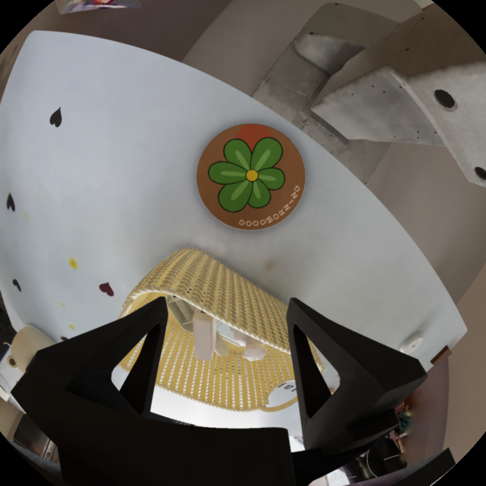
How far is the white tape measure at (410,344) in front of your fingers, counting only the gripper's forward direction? 89 millimetres more.
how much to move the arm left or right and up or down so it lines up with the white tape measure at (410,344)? Shift it 347 millimetres to the right and 230 millimetres down.
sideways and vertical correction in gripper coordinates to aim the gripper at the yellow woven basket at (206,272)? To center the yellow woven basket at (206,272) on the tool axis, the gripper moves 19 millimetres to the left and 15 millimetres down.
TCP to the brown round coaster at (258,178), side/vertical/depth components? 25 millimetres to the right, 56 millimetres up and 97 millimetres forward from the fingertips.
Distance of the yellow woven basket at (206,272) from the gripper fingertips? About 65 millimetres.
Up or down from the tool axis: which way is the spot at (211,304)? To aim directly at the spot at (211,304), the end effector must shift, in its own frame, down.
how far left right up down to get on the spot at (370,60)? 242 millimetres to the right and 280 millimetres up should do it.
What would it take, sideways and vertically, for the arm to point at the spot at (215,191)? 12 millimetres to the left and 44 millimetres up.
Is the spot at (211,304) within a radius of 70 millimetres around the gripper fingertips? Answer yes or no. yes
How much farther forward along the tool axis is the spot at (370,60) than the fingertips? Roughly 245 millimetres.
